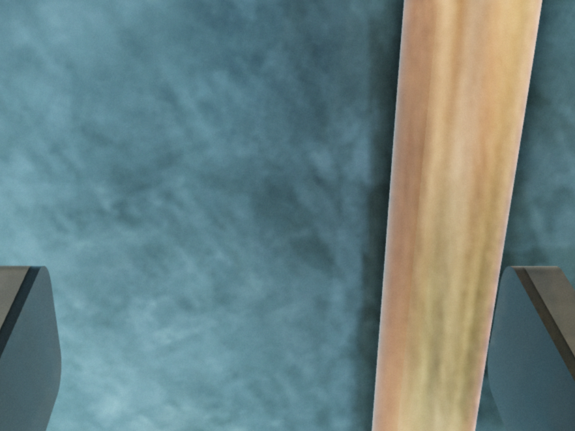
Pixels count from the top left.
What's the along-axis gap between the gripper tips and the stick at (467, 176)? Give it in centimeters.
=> 4.4 centimeters
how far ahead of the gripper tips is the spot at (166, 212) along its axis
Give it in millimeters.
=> 68 millimeters
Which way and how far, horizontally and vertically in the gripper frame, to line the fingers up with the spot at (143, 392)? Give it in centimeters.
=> 3.2 centimeters to the left, 6.9 centimeters down
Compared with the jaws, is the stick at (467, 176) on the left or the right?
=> Right
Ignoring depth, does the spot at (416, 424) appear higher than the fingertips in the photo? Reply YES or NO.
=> NO
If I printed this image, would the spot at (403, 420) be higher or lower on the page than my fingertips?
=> Lower
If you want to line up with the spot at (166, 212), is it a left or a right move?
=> Left
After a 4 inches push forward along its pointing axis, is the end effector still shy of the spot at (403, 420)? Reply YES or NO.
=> NO
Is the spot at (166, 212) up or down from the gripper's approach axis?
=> Down
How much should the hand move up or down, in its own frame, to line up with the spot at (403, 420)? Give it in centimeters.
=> 5.9 centimeters down
